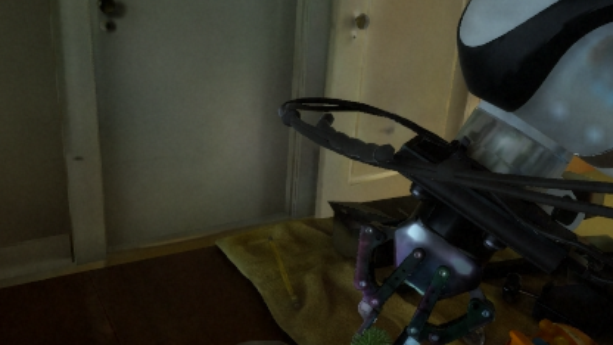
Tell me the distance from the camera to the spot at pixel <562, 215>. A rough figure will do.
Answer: About 0.51 m.
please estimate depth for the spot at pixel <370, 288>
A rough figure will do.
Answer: About 0.54 m.
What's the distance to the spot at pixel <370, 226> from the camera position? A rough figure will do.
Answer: About 0.53 m.
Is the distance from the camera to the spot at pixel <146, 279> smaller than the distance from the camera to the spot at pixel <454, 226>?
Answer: No.
